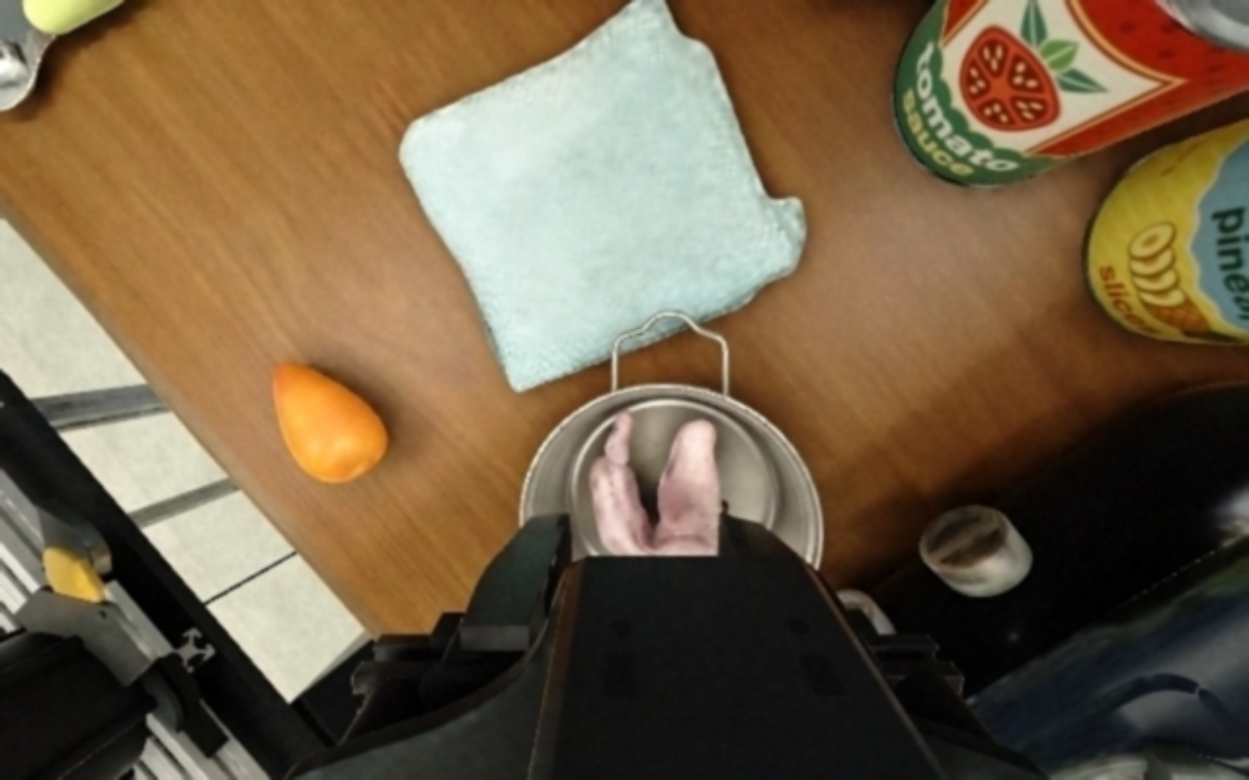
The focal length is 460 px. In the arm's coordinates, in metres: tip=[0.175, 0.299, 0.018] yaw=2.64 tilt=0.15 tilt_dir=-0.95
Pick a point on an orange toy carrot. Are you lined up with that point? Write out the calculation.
Orange toy carrot: at (348, 441)
Going straight down, the gripper lands at: (660, 467)
Error right in the image ≈ -0.114 m
Error up in the image ≈ 0.015 m
Image right, in the arm's axes = (cos(yaw), sin(yaw)) = (cos(2.64), sin(2.64)) = (-0.877, 0.481)
Image up, in the arm's axes = (-sin(yaw), cos(yaw)) = (-0.481, -0.877)
Move = error right × image right + error up × image up = -0.114 × (-0.877, 0.481) + 0.015 × (-0.481, -0.877) = (0.093, -0.068) m
New position = tip + move = (0.175, 0.299) + (0.093, -0.068) = (0.268, 0.231) m
Distance to move = √(0.093² + (-0.068)²) = 0.115 m
Lined up (within 0.02 m)? 0.115 ≥ 0.02, so no
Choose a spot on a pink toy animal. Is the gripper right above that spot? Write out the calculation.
Pink toy animal: at (619, 502)
Going straight down, the gripper lands at: (660, 467)
Error right in the image ≈ -0.014 m
Error up in the image ≈ -0.008 m
Image right, in the arm's axes = (cos(yaw), sin(yaw)) = (cos(2.64), sin(2.64)) = (-0.877, 0.481)
Image up, in the arm's axes = (-sin(yaw), cos(yaw)) = (-0.481, -0.877)
Move = error right × image right + error up × image up = -0.014 × (-0.877, 0.481) + (-0.008) × (-0.481, -0.877) = (0.016, 0.000) m
New position = tip + move = (0.175, 0.299) + (0.016, 0.000) = (0.191, 0.299) m
Distance to move = √(0.016² + 0.000²) = 0.016 m
Lined up (within 0.02 m)? 0.016 < 0.02, so yes
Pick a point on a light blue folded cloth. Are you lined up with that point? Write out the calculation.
Light blue folded cloth: at (553, 231)
Going straight down, the gripper lands at: (660, 467)
Error right in the image ≈ -0.039 m
Error up in the image ≈ 0.090 m
Image right, in the arm's axes = (cos(yaw), sin(yaw)) = (cos(2.64), sin(2.64)) = (-0.877, 0.481)
Image up, in the arm's axes = (-sin(yaw), cos(yaw)) = (-0.481, -0.877)
Move = error right × image right + error up × image up = -0.039 × (-0.877, 0.481) + 0.090 × (-0.481, -0.877) = (-0.009, -0.098) m
New position = tip + move = (0.175, 0.299) + (-0.009, -0.098) = (0.166, 0.201) m
Distance to move = √((-0.009)² + (-0.098)²) = 0.098 m
Lined up (within 0.02 m)? 0.098 ≥ 0.02, so no
